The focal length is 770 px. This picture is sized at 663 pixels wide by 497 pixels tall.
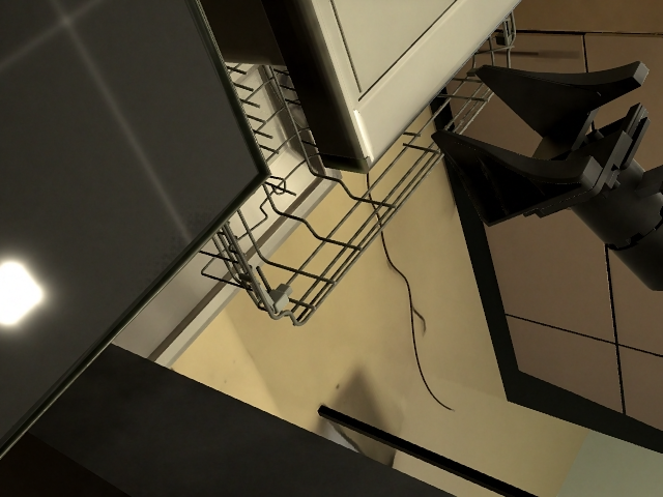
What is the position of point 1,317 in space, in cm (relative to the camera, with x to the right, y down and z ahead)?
(-10.5, 2.2, 24.4)

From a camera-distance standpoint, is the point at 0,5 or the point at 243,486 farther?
the point at 243,486

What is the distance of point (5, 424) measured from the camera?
0.830 ft

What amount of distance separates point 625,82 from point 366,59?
0.251 metres

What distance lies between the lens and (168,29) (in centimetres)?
27.3

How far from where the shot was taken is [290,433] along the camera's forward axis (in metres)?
0.632

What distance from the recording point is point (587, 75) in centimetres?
57.0

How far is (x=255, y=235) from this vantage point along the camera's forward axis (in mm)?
1295

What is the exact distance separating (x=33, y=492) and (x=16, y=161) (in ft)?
1.754

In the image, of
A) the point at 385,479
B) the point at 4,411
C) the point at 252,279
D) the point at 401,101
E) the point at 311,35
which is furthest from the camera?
the point at 252,279

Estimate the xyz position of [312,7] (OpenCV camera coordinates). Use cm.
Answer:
(-0.9, -10.8, 34.5)

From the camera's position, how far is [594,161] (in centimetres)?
49.8

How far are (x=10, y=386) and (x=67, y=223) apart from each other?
5.6 centimetres

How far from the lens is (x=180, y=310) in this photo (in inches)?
47.24

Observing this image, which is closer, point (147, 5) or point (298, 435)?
point (147, 5)

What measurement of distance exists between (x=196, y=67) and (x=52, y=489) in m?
0.495

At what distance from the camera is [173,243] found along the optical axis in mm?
294
